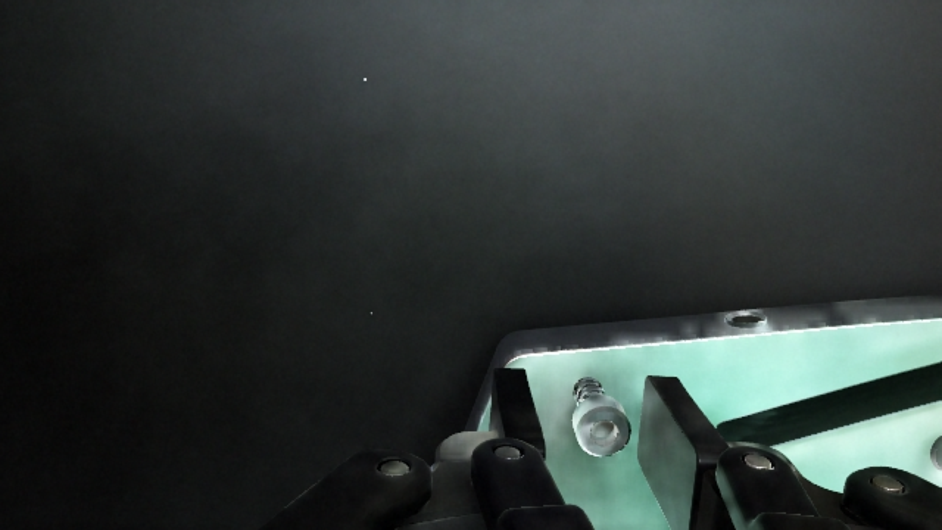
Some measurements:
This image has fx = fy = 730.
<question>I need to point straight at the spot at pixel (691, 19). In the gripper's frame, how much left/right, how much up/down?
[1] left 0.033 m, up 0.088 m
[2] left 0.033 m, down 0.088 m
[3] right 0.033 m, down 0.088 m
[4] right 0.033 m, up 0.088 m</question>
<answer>[4]</answer>
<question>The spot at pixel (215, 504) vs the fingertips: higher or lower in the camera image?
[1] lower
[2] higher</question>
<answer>[1]</answer>
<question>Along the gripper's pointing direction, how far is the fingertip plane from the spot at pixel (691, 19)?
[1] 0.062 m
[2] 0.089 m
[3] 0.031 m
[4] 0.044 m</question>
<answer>[4]</answer>
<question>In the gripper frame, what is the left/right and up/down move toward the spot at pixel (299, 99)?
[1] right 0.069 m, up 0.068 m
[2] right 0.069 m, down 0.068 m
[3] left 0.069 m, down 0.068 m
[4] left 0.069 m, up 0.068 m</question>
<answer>[4]</answer>
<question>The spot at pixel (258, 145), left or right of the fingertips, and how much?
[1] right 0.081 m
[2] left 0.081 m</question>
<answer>[2]</answer>
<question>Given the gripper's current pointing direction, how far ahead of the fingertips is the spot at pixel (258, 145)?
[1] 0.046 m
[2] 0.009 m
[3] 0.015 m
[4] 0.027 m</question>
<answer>[1]</answer>
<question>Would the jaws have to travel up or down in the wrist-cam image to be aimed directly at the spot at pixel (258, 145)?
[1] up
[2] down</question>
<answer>[1]</answer>
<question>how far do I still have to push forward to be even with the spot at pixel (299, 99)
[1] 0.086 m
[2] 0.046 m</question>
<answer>[2]</answer>
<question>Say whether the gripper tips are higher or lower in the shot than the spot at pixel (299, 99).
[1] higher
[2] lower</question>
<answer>[2]</answer>
